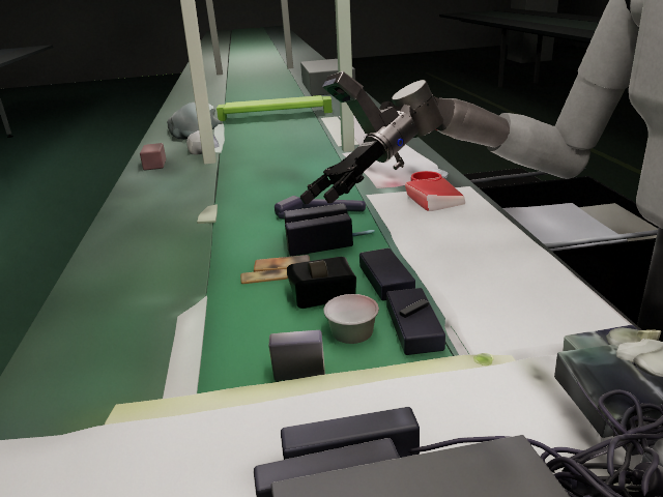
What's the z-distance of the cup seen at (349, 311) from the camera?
34.0 inches
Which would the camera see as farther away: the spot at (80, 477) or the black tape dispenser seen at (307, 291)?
the black tape dispenser seen at (307, 291)
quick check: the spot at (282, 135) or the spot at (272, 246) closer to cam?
the spot at (272, 246)
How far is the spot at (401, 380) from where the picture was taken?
27.8 inches
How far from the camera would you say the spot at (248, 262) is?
44.3 inches
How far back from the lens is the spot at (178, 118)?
83.9 inches
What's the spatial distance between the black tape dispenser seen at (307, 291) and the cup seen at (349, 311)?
4.0 inches
